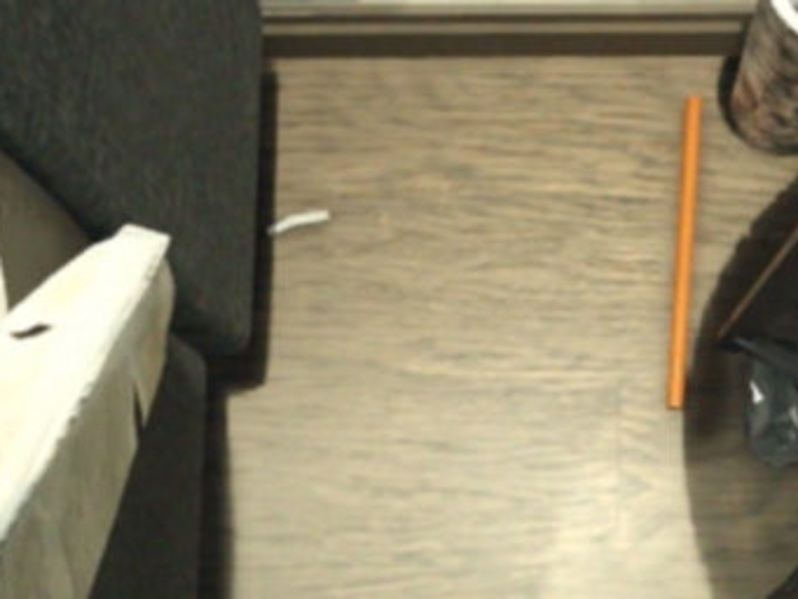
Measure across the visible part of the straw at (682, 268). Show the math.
Actual span ≈ 21.8 cm
Endpoints: (674, 409), (694, 96)
Span in pixels = √((694 − 674)² + (409 − 96)²) = 314 px
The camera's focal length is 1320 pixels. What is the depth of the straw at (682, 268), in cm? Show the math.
Distance = focal length × actual span ÷ span in pixels = 1320 × 21.8 ÷ 314 = 91.6 cm
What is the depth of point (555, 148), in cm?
91.4
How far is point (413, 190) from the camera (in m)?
0.912
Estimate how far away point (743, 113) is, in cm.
88.4
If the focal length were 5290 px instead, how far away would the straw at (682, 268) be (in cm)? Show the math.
Distance = focal length × actual span ÷ span in pixels = 5290 × 21.8 ÷ 314 = 367.3 cm
